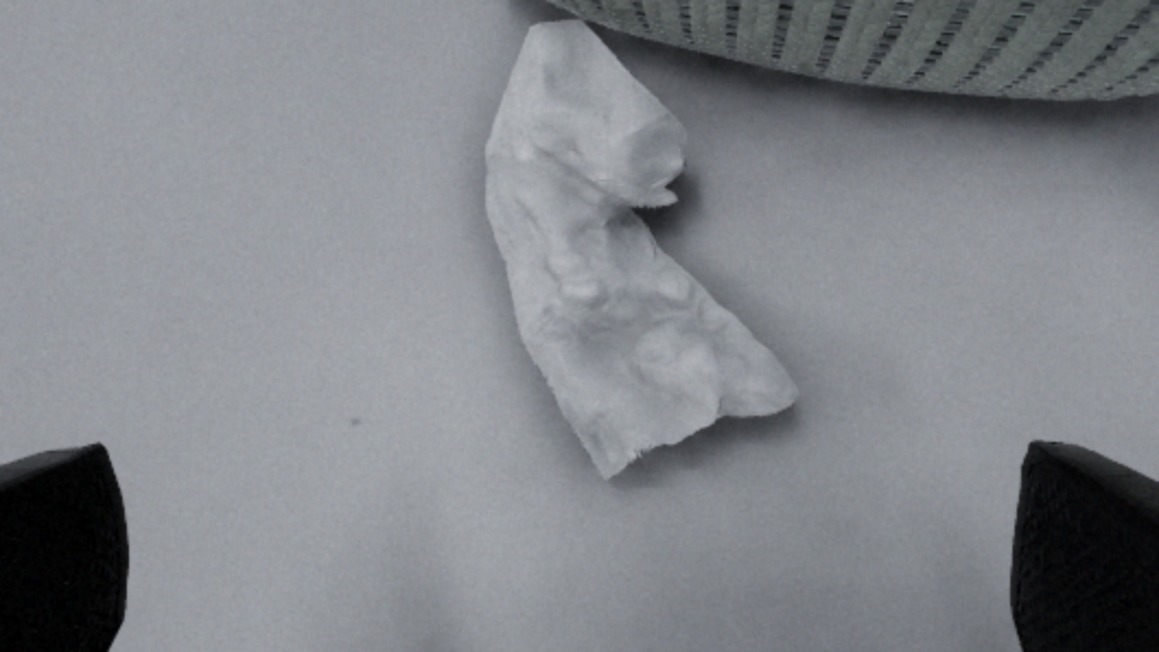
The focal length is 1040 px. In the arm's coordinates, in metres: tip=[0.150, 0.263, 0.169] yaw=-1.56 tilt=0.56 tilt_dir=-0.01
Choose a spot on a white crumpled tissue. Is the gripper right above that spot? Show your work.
White crumpled tissue: at (576, 305)
Going straight down, the gripper lands at: (611, 555)
Gap right in the image: about -0.008 m
Gap up in the image: about 0.051 m
Image right, in the arm's axes = (cos(yaw), sin(yaw)) = (cos(-1.56), sin(-1.56)) = (0.011, -1.000)
Image up, in the arm's axes = (-sin(yaw), cos(yaw)) = (1.000, 0.011)
Move = gap right * image right + gap up * image up = -0.008 * (0.011, -1.000) + 0.051 * (1.000, 0.011) = (0.051, 0.009) m
New position = tip + move = (0.150, 0.263) + (0.051, 0.009) = (0.201, 0.272) m
Distance to move = sqrt(0.051^2 + 0.009^2) = 0.052 m
Lined up (within 0.02 m)? 0.052 >= 0.02, so no
